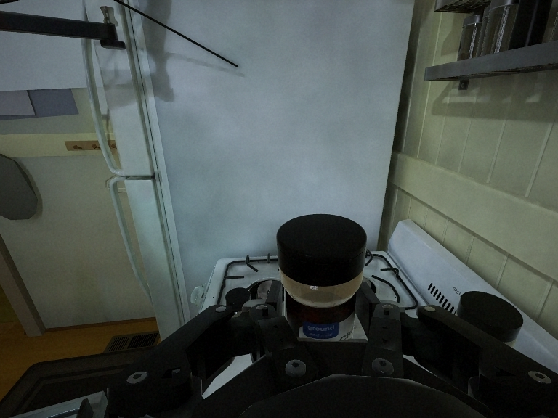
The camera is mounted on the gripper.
Q1. Depth of the fridge door at x=149, y=205 from the viewer? No need to be exact.
A1. ~76 cm

Q2. Checking: how far is the spot at pixel x=420, y=161 from the spot at pixel x=195, y=131? No need to be exact.
A2. ~60 cm

Q3. which is nearer, the stove grate at x=223, y=286 or the spot at pixel x=23, y=54
A3. the stove grate at x=223, y=286

Q4. For this image, determine the depth of the spot at pixel x=94, y=225. No need to be exact.
A4. ~160 cm

Q5. Which has the lower depth value, the spot at pixel x=528, y=390 or the spot at pixel x=195, y=131?
A5. the spot at pixel x=528, y=390

